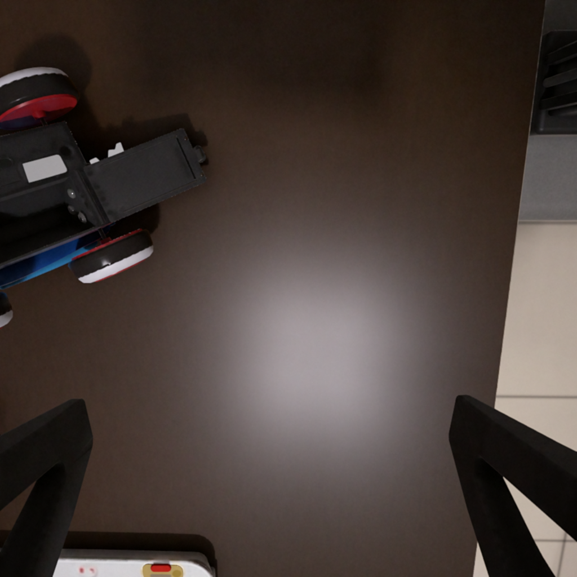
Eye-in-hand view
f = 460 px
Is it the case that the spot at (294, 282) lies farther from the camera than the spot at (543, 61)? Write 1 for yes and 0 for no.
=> 0
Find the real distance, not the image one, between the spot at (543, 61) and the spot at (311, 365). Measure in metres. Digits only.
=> 0.719
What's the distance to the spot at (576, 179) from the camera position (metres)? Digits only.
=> 0.874
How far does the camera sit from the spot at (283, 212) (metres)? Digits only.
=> 0.302
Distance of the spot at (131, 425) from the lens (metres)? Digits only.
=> 0.345
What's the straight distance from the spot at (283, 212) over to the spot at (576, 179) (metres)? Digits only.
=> 0.805
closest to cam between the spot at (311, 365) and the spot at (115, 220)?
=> spot at (115, 220)
